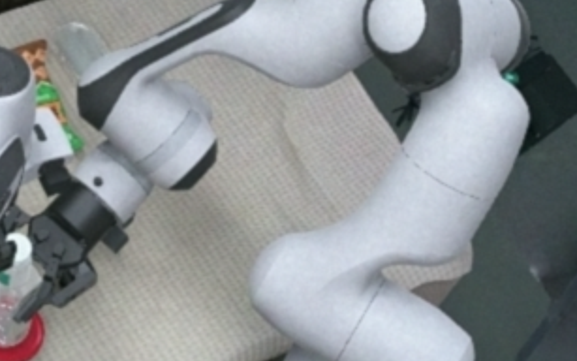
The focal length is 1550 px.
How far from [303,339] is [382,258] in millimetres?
129

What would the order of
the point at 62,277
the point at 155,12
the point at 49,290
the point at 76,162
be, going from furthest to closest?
the point at 155,12, the point at 76,162, the point at 62,277, the point at 49,290

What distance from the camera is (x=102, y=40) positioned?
221.3 centimetres

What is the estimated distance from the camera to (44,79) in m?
2.138

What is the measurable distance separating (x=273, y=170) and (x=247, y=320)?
23.8 cm

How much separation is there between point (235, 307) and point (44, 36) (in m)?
0.490

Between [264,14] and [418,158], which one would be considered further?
[264,14]

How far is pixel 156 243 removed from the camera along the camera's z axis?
6.755ft

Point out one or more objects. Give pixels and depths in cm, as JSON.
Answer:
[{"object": "clear plastic bottle", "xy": [0, 328], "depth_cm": 185.8}]

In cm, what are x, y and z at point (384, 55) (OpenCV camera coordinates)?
(9.4, -12.3, 153.0)

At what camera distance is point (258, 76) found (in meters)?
2.239

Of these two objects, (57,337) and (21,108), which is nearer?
(21,108)

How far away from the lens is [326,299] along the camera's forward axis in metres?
1.608

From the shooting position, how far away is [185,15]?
2268mm

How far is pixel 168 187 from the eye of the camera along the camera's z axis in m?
1.803

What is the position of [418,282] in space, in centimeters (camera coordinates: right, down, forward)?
(17.5, 13.8, 211.4)

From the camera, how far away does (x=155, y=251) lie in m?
2.052

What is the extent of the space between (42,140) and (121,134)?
20.7 centimetres
